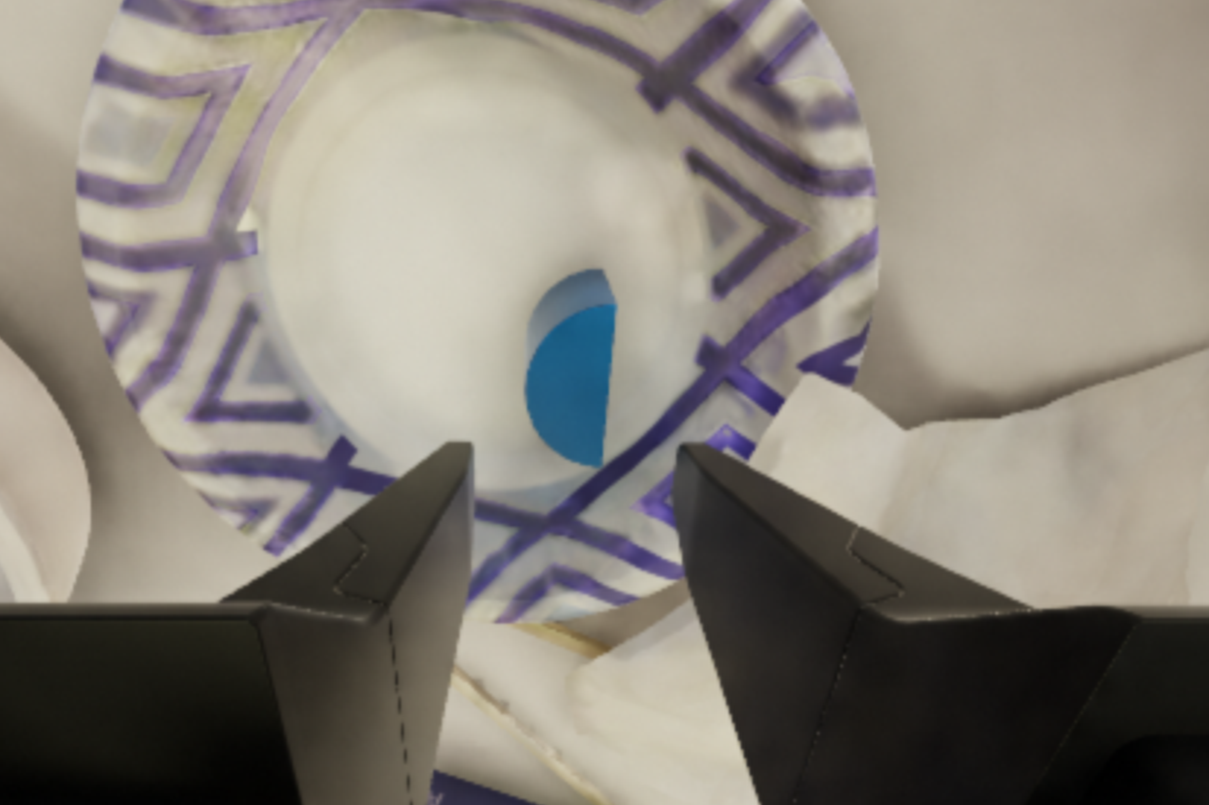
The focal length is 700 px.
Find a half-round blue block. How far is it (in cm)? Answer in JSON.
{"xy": [575, 393], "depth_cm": 14.4}
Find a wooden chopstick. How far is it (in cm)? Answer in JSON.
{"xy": [463, 680], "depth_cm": 23.0}
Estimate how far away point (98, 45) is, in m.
0.147
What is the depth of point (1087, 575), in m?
0.177
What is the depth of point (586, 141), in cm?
14.7
